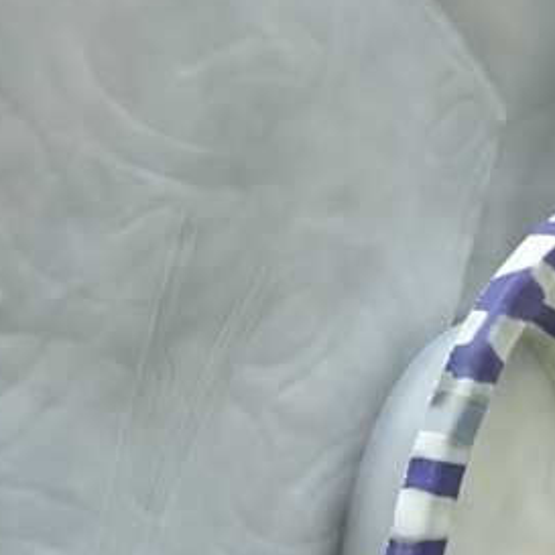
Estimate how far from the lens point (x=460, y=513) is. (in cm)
About 19.1 cm
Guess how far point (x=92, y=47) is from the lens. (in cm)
About 12.6 cm
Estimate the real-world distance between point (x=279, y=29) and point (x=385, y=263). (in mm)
About 49 mm
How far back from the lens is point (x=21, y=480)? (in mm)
About 118 mm
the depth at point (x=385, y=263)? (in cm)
About 16.7 cm
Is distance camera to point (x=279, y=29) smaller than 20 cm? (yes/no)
Yes
